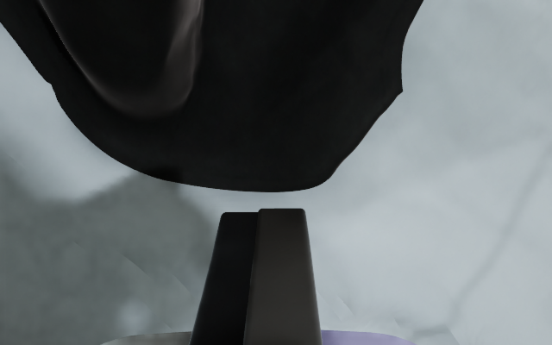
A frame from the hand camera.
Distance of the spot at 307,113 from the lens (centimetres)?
Looks like 12.4 centimetres.
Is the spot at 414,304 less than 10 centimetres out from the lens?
no
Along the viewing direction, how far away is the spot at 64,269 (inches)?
The depth is 4.7 inches.
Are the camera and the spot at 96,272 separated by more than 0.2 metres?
no
